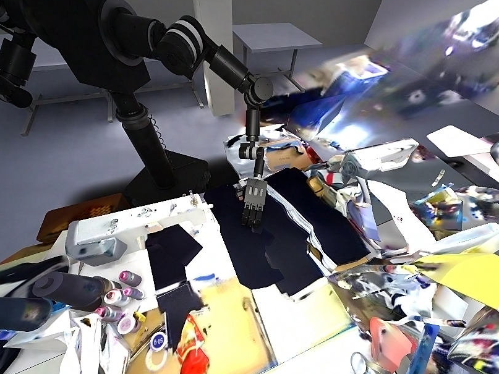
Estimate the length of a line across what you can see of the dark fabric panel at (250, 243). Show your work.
Physical span ≈ 65.7 cm
Opposite edges: (225, 184), (268, 286)
Apparent span = sqrt((268 - 225)^2 + (286 - 184)^2) = 111 px
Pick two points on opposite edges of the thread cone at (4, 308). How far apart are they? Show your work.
Physical span ≈ 8.3 cm
Opposite edges: (4, 329), (5, 297)
Apparent span = sqrt((5 - 4)^2 + (329 - 297)^2) = 32 px
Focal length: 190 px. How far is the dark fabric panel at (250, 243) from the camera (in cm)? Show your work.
Distance = focal length * physical span / apparent span = 190 * 65.7 / 111 = 112.5 cm
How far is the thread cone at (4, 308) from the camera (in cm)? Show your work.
Distance = focal length * physical span / apparent span = 190 * 8.3 / 32 = 49.3 cm
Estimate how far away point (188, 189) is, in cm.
162.1
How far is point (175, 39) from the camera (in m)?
0.69
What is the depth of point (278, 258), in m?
0.98
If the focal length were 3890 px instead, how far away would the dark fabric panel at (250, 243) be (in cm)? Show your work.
Distance = focal length * physical span / apparent span = 3890 * 65.7 / 111 = 2302.5 cm
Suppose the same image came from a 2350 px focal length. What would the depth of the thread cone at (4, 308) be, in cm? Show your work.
Distance = focal length * physical span / apparent span = 2350 * 8.3 / 32 = 609.5 cm
